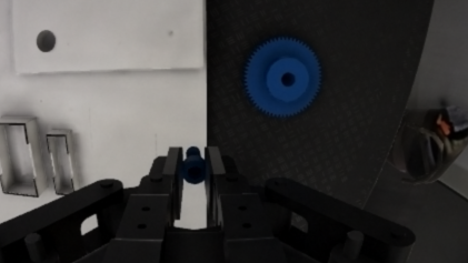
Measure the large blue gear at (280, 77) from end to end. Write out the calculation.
Real span ≈ 6.1 cm
Opposite edges: (254, 104), (309, 48)
Apparent span = sqrt((309 - 254)^2 + (104 - 48)^2) = 78 px
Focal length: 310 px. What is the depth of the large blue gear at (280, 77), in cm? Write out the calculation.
Distance = focal length * real span / apparent span = 310 * 6.1 / 78 = 24.2 cm
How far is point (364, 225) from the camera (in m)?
0.075
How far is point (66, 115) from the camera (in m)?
0.234
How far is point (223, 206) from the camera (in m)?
0.084
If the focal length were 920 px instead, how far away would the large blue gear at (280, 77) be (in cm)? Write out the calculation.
Distance = focal length * real span / apparent span = 920 * 6.1 / 78 = 71.9 cm
